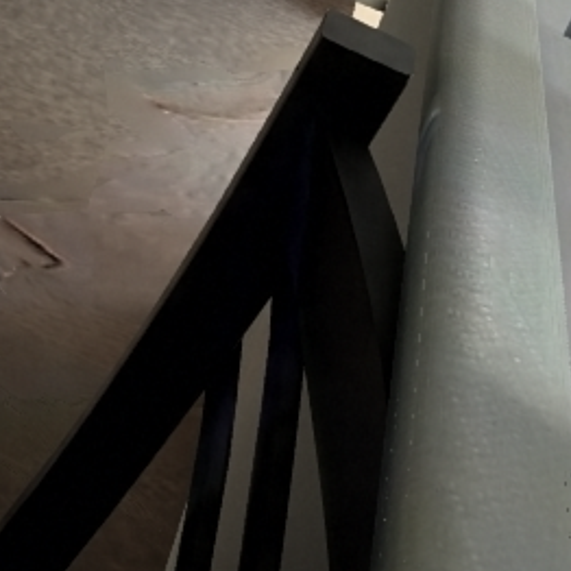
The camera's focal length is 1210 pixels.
**Question:** From where this photo was taken, how far away is point (284, 336) in m? Answer in a sentence.
**Answer:** The z-distance from the camera to point (284, 336) is 0.38 m.

**Question:** please estimate depth for point (332, 487)
In m, please. Answer in a sentence.
**Answer:** Point (332, 487) is at a depth of 0.30 m.

**Question:** Give an estimate of the distance between the chair @ (332, 249) and point (332, 487). In m, please. Answer in a sentence.
**Answer:** Point (332, 487) lies at a distance from the chair @ (332, 249) of about 0.07 m.

**Question:** So how far away from us is the chair @ (332, 249) in this picture in m? Answer in a sentence.
**Answer:** The distance from the camera to the chair @ (332, 249) is 0.33 m.

**Question:** Looking at this photo, what's the depth of point (31, 256) in m? Answer in a sentence.
**Answer:** The distance from the camera to point (31, 256) is 1.69 m.

**Question:** Let me know the depth of point (96, 260). In m, please. Answer in a sentence.
**Answer:** Point (96, 260) has a depth from the camera of 1.73 m.

**Question:** Need depth of point (49, 238) from the camera. In m, please. Answer in a sentence.
**Answer:** Looking through the camera, point (49, 238) is about 1.73 m away.

